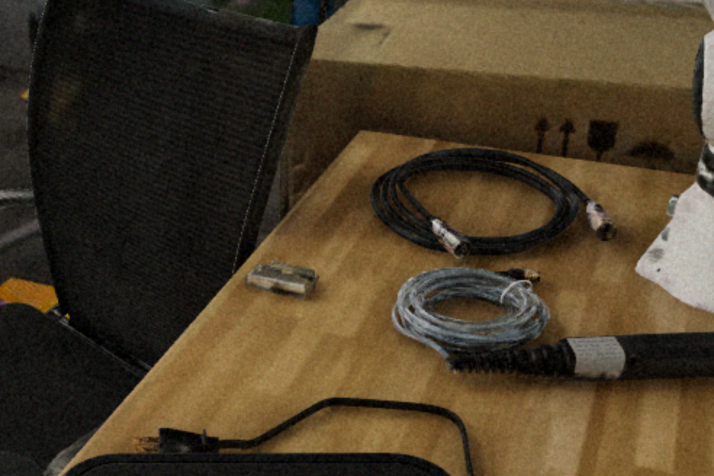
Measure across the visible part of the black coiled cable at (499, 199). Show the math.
Physical size ≈ 24.7 cm
Edge pixels: (372, 208), (586, 194)
Size in the image = sqrt((586 - 372)^2 + (208 - 194)^2) = 214 px
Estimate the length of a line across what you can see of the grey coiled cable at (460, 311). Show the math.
Physical size ≈ 13.9 cm
Edge pixels: (399, 311), (548, 311)
Size in the image = 548 - 399 = 149 px
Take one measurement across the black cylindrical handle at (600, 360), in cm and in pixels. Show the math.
Physical size ≈ 4.0 cm
Edge pixels: (599, 335), (601, 381)
Size in the image = sqrt((601 - 599)^2 + (381 - 335)^2) = 46 px
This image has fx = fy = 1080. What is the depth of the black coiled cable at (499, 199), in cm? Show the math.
Depth = focal length * physical size / size in the image = 1080 * 24.7 / 214 = 124.7 cm
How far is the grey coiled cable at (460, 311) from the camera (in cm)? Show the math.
Depth = focal length * physical size / size in the image = 1080 * 13.9 / 149 = 100.8 cm
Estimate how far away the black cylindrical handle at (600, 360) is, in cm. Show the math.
Depth = focal length * physical size / size in the image = 1080 * 4.0 / 46 = 93.9 cm
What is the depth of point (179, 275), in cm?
130.4
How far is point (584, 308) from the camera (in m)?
1.034
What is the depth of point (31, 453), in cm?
122.6
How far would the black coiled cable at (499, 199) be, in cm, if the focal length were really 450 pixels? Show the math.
Depth = focal length * physical size / size in the image = 450 * 24.7 / 214 = 51.9 cm
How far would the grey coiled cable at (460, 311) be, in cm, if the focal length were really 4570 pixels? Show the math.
Depth = focal length * physical size / size in the image = 4570 * 13.9 / 149 = 426.3 cm
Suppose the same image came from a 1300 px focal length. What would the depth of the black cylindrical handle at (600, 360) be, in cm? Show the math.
Depth = focal length * physical size / size in the image = 1300 * 4.0 / 46 = 113.0 cm
